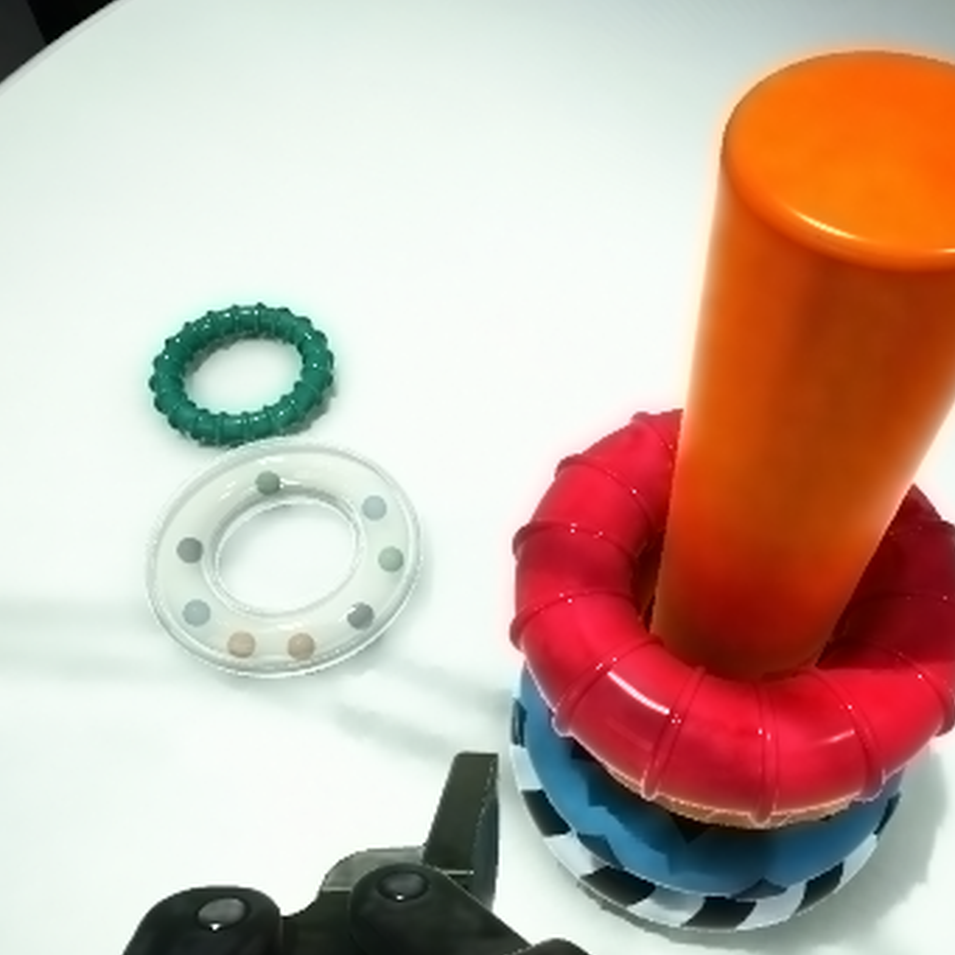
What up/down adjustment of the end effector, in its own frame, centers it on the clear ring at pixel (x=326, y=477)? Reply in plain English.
About 3.1 cm up.
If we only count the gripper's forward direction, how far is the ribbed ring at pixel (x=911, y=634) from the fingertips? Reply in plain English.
Roughly 2.3 cm ahead of the tips.
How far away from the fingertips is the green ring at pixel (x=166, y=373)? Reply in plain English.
Around 26.2 cm, I'd say.
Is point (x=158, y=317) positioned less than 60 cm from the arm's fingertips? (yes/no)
yes
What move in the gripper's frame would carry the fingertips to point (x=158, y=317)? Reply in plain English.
In the tool frame, the offset from the fingertips to point (x=158, y=317) is 19.0 cm to the left, 8.1 cm up and 22.3 cm forward.
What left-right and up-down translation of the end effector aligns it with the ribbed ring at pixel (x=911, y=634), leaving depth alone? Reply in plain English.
3.2 cm to the right and 2.0 cm up to line up with the ribbed ring at pixel (x=911, y=634).
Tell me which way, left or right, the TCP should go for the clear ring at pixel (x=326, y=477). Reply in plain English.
Easy: left.
